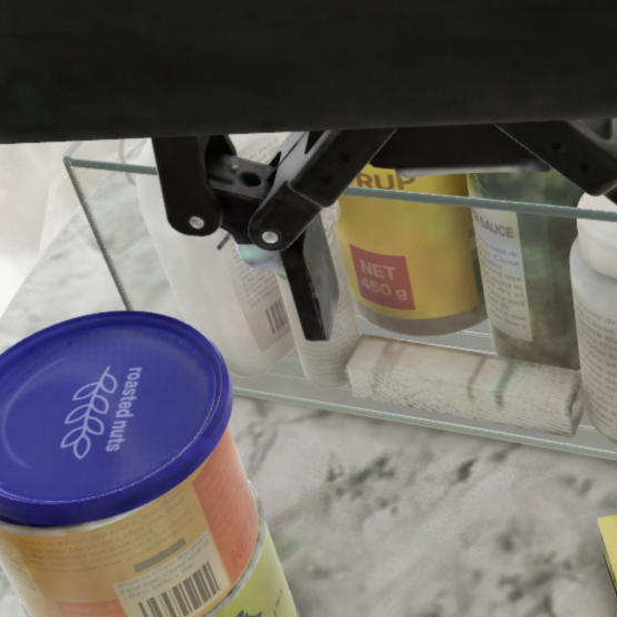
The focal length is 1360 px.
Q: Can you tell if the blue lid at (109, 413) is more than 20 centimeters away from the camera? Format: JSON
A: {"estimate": true}
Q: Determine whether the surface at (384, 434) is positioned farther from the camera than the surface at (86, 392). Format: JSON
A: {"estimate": true}
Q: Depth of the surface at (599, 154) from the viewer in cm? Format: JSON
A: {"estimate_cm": 30.4}
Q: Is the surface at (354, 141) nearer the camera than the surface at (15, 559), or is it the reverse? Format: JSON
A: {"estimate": "surface at (354, 141)"}
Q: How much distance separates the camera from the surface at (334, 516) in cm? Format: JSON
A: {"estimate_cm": 52.8}
